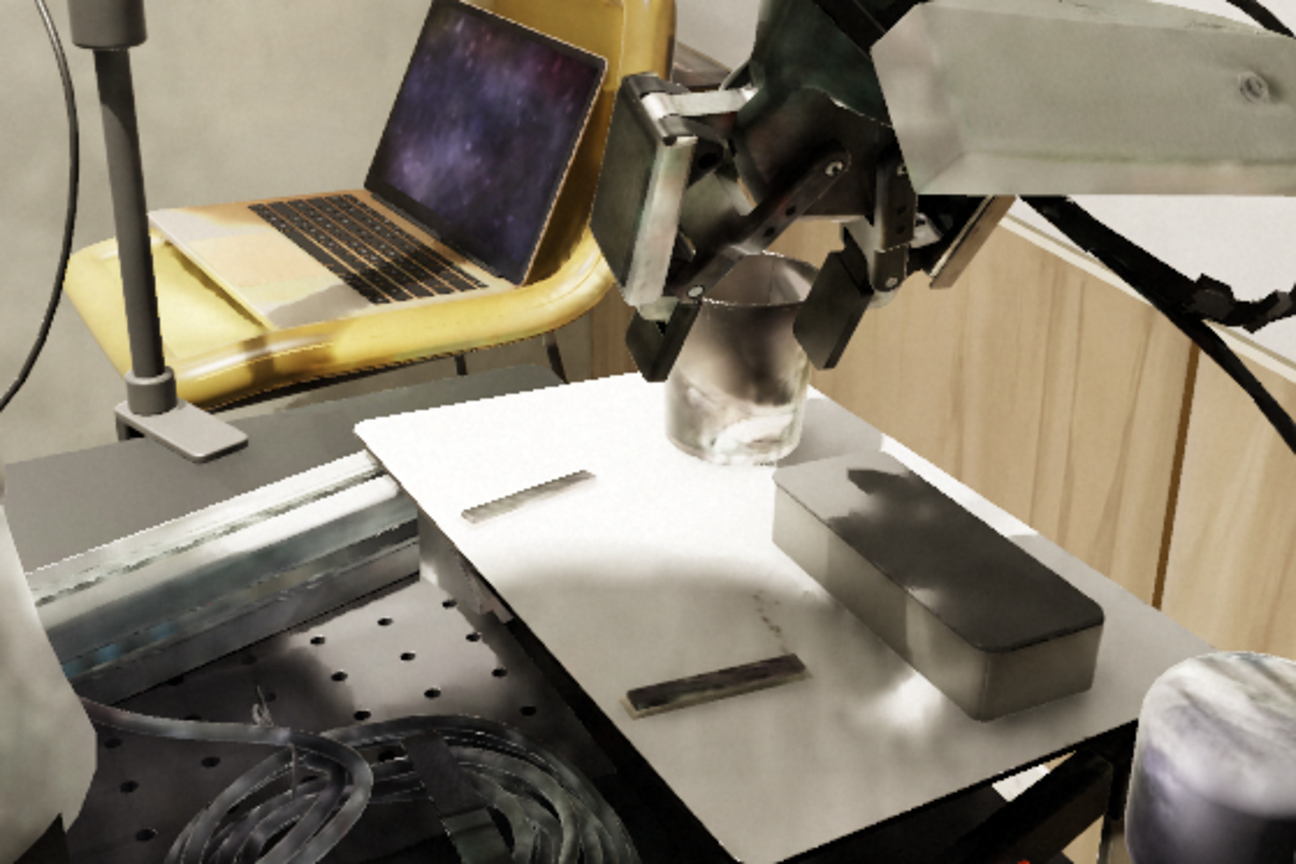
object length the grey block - 13.3 cm
